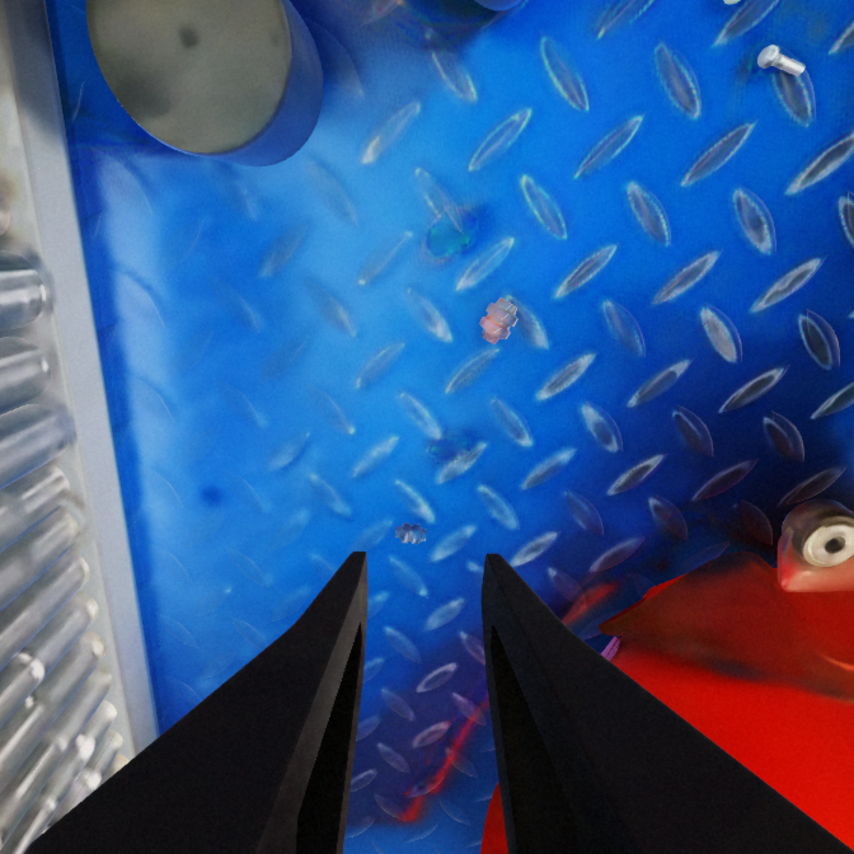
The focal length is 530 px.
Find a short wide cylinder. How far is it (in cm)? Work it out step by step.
Location: (249, 55)
Edge pixels: (100, 69), (321, 69)
Size in pixels = 321 - 100 = 221 px
Real size ≈ 7.0 cm
Distance = focal length × real size / size in pixels = 530 × 7.0 / 221 = 16.8 cm
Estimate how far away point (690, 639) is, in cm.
20.9
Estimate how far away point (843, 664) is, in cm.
18.1
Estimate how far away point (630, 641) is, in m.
0.225
